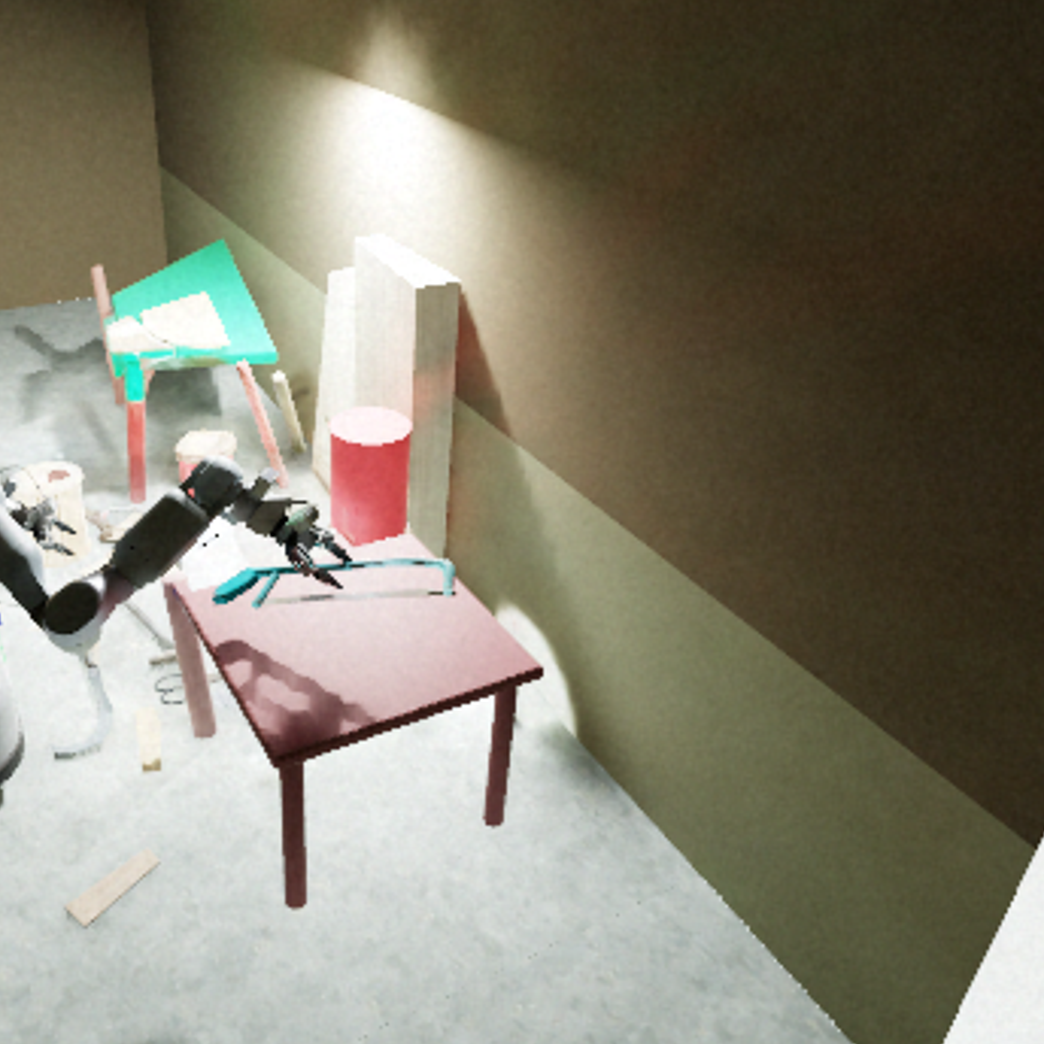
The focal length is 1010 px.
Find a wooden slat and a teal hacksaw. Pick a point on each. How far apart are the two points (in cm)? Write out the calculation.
Wooden slat: at (89, 908), depth ≈ 191.5 cm
Teal hacksaw: at (229, 587), depth ≈ 195.0 cm
Difference in the image plane ≈ 65.8 cm
Depth difference = 195.0 - 191.5 = 3.5 cm
Total distance = sqrt(difference in the image plane^2 + depth difference^2) = sqrt(65.8^2 + 3.5^2) = 65.9 cm
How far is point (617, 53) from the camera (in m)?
1.760
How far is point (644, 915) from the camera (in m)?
1.934
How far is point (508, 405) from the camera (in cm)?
232.7
